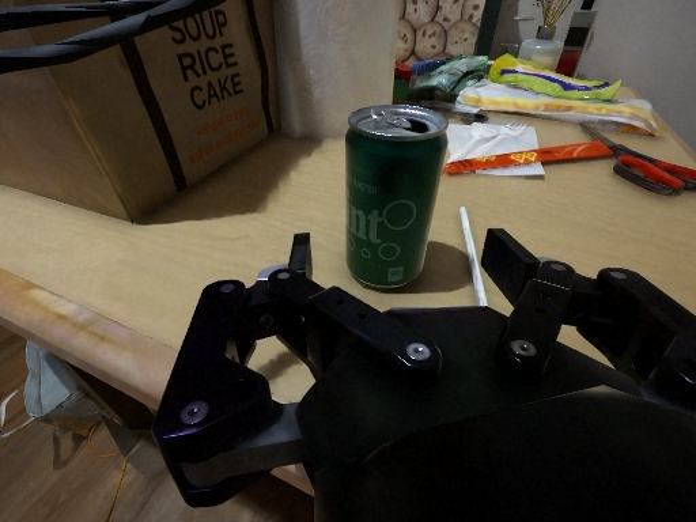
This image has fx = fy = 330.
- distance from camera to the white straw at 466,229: 10.7 inches
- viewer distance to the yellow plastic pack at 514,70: 22.2 inches
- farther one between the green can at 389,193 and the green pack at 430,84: The green pack
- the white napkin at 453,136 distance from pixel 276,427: 18.1 inches
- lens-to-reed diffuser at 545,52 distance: 23.9 inches
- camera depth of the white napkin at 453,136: 17.7 inches
